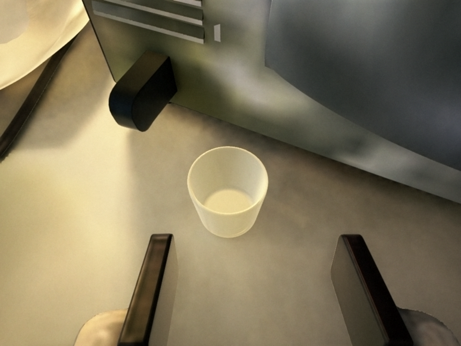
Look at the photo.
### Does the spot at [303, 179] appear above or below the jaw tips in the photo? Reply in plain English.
In the photo, the spot at [303, 179] is above the jaw tips.

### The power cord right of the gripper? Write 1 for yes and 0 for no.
0

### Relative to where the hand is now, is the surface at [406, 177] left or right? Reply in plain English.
Easy: right.

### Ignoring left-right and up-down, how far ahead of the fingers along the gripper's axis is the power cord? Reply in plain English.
About 137mm, forward only.

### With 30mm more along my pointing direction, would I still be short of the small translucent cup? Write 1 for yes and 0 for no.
1

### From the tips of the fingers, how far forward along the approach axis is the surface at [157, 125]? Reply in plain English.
The surface at [157, 125] is 121mm ahead.

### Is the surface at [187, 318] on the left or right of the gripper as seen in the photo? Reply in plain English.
Left, that's it.

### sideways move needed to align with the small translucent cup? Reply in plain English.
From here, 6mm to the left.

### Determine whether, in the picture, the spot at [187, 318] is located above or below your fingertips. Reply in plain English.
The spot at [187, 318] appears below the fingertips in the picture.

